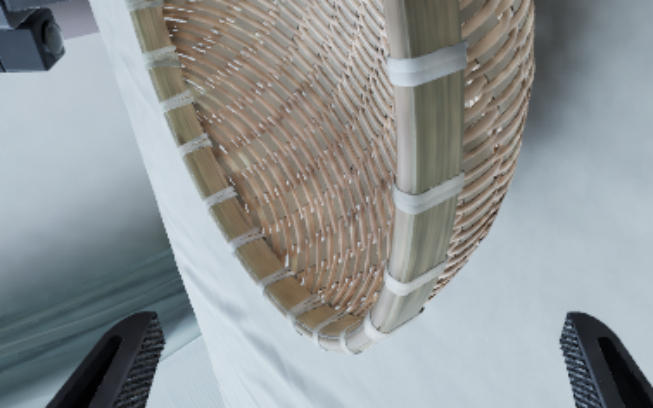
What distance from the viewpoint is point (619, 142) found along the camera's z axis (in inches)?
7.82

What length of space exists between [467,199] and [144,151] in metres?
1.128

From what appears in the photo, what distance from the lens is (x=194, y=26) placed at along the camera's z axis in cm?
37.7

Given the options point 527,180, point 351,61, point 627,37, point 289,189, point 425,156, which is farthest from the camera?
point 289,189

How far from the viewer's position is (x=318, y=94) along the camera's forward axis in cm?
36.1

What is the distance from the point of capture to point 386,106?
312 millimetres

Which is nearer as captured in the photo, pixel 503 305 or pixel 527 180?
pixel 527 180

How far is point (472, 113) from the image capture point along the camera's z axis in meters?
0.156

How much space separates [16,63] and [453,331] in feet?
0.971

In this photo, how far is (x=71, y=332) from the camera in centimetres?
193.9

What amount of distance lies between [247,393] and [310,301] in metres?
0.929

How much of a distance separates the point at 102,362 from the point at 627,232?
0.172 meters

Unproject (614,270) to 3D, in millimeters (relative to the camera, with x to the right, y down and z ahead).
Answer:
(106, 24, 220)

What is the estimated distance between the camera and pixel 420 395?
16.62 inches

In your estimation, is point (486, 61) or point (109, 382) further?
point (486, 61)

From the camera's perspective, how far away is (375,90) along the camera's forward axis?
0.317 meters

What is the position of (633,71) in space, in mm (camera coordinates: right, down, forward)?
(94, -41, 186)

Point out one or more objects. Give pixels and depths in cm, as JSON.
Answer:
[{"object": "woven basket", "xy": [477, 73], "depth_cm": 15.3}]
